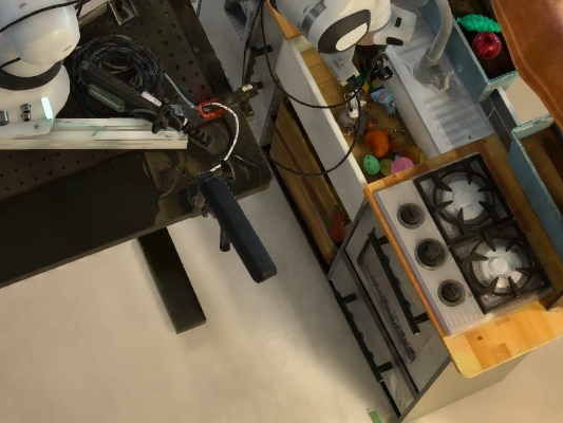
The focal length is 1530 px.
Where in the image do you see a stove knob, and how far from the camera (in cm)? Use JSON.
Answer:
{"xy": [429, 254], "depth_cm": 271.9}

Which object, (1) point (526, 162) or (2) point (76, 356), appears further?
(2) point (76, 356)

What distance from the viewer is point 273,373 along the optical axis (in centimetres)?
323.6

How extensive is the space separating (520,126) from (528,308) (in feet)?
1.075

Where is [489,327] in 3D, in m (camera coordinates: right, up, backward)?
(0.369, -0.205, -2.724)

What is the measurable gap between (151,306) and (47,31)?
1.166 meters

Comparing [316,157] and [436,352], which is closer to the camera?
[436,352]

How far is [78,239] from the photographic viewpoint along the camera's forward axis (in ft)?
8.346

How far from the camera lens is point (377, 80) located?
2867 millimetres

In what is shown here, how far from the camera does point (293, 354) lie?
325.8cm

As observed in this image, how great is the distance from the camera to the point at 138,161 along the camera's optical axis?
8.560ft

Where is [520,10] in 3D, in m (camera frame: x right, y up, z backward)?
(0.387, 0.326, -2.487)

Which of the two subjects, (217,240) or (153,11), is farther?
(217,240)

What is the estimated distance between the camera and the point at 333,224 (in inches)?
121.65

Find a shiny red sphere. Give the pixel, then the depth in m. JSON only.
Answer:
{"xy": [481, 42], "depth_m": 2.751}

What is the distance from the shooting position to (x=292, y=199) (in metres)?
3.327

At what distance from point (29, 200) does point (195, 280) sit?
789 mm

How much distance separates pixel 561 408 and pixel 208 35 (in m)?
1.126

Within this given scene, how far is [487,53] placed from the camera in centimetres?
275.2

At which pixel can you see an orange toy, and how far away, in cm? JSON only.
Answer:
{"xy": [379, 143], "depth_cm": 287.0}
